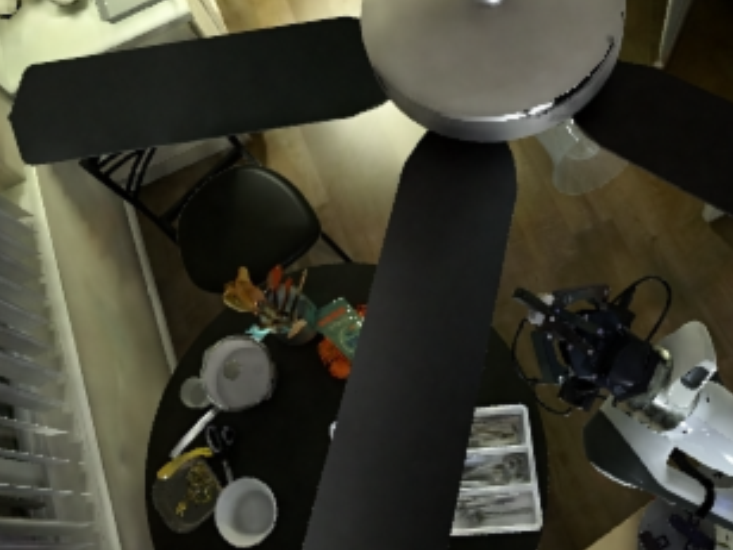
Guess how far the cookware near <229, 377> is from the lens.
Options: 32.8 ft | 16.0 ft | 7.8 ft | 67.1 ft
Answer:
7.8 ft
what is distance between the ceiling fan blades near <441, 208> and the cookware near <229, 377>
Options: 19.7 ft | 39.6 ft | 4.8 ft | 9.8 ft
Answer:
4.8 ft
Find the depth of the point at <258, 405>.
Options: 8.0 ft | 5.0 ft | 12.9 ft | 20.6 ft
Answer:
8.0 ft
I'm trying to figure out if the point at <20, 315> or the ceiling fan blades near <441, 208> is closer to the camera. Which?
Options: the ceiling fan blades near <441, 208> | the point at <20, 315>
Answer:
the ceiling fan blades near <441, 208>
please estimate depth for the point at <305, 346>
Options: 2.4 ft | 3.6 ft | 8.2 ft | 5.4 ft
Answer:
8.2 ft
